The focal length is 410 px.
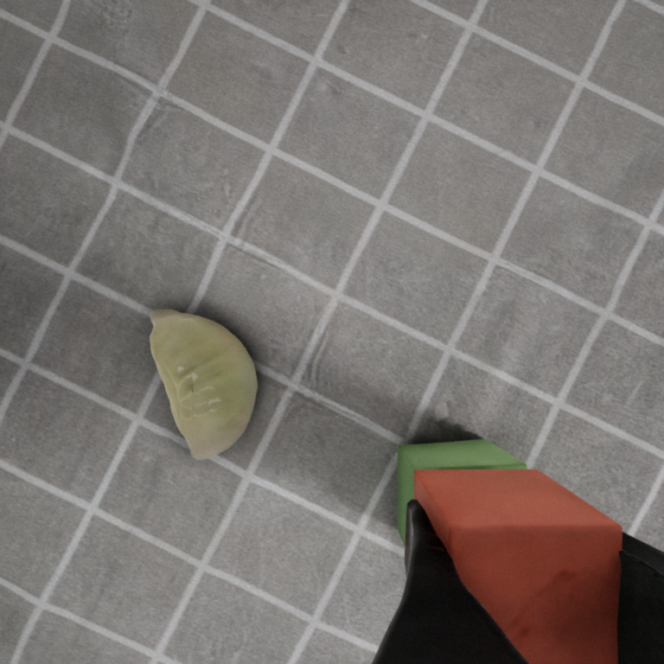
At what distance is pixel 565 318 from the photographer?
0.158 m

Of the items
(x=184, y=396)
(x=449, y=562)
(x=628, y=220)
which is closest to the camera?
(x=449, y=562)

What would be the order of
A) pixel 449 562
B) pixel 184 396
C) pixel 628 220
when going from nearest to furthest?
pixel 449 562
pixel 184 396
pixel 628 220

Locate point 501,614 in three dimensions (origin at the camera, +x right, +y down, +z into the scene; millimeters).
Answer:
(34, 56, 82)

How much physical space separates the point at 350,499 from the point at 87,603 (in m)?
0.107

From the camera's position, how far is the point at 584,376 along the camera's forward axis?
0.518 feet

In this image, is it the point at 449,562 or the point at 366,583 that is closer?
the point at 449,562

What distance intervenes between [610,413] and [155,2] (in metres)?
0.235

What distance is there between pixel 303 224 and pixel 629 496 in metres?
0.164

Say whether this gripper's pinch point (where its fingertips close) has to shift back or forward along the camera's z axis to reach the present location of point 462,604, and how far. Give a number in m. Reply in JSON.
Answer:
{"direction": "back", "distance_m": 0.047}

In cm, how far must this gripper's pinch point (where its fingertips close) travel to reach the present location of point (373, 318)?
7.8

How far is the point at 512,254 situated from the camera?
0.157 m

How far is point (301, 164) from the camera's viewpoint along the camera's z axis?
15.8 centimetres

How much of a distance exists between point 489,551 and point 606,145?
158 mm

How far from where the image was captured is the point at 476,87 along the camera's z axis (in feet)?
0.519

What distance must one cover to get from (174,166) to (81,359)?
0.269ft

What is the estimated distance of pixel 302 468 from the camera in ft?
0.518

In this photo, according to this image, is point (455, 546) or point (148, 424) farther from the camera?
point (148, 424)

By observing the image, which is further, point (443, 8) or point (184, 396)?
point (443, 8)

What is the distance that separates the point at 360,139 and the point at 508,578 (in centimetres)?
14.7

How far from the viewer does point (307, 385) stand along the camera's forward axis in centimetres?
15.7

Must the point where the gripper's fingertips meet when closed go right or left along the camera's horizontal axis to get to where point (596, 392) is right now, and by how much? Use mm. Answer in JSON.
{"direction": "right", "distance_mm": 61}

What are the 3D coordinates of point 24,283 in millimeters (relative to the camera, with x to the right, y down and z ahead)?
(-118, -19, 157)

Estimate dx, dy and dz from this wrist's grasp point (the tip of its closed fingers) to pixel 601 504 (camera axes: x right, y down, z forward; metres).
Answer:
(0.063, 0.013, 0.046)

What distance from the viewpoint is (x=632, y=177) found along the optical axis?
15.8 centimetres

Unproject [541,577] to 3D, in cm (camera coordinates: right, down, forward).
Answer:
(4.2, 4.9, 8.2)

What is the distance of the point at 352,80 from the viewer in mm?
158
